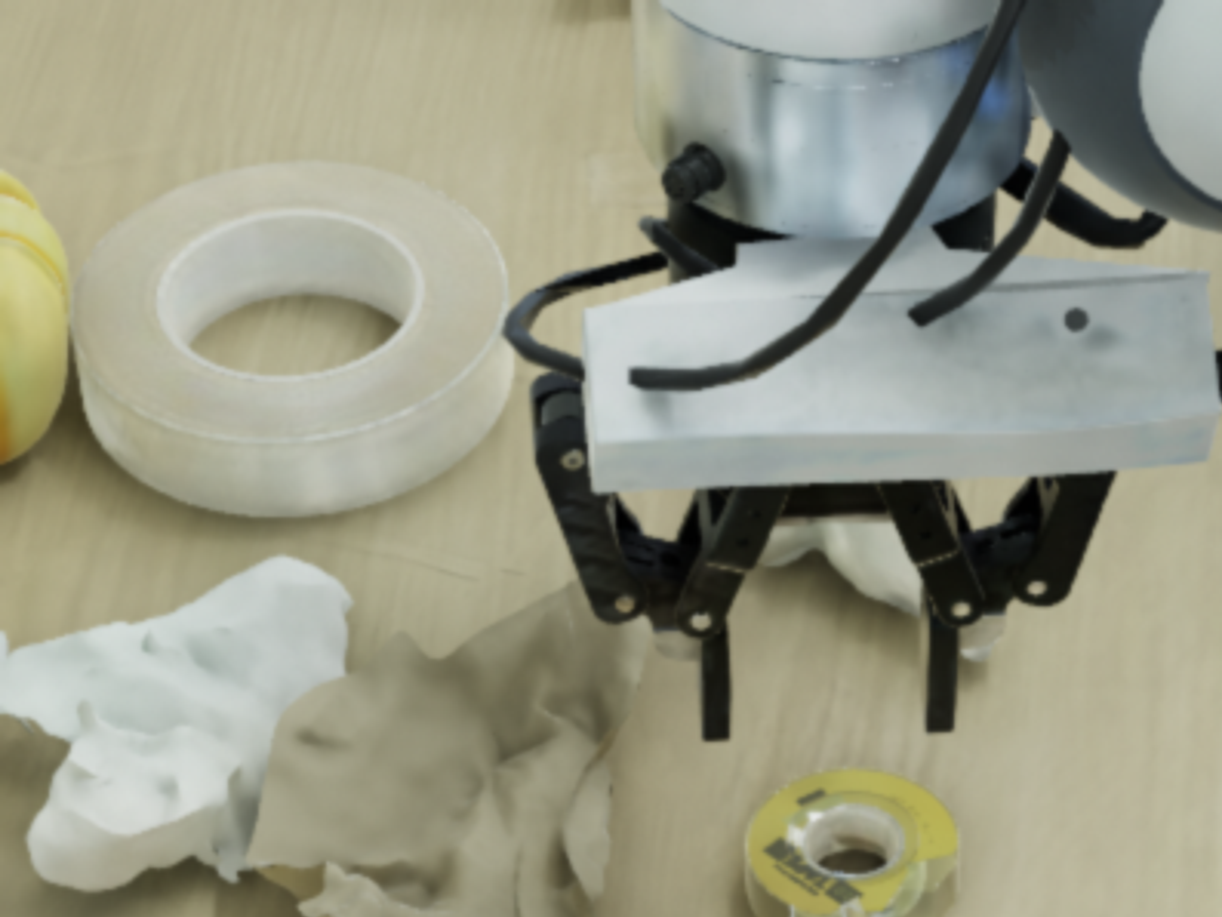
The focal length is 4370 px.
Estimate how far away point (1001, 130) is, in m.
0.937
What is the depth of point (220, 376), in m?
1.258
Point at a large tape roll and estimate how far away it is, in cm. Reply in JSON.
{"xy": [324, 432], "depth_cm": 124.0}
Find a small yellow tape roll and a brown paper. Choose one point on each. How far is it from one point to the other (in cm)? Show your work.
Small yellow tape roll: pixel (835, 915), depth ≈ 111.8 cm
Brown paper: pixel (367, 792), depth ≈ 114.5 cm
Difference in the image plane ≈ 12.6 cm
Depth difference = 114.5 − 111.8 = 2.7 cm
Total distance = √(difference in the image plane² + depth difference²) = √(12.6² + 2.7²) = 12.9 cm
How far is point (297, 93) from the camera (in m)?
1.408
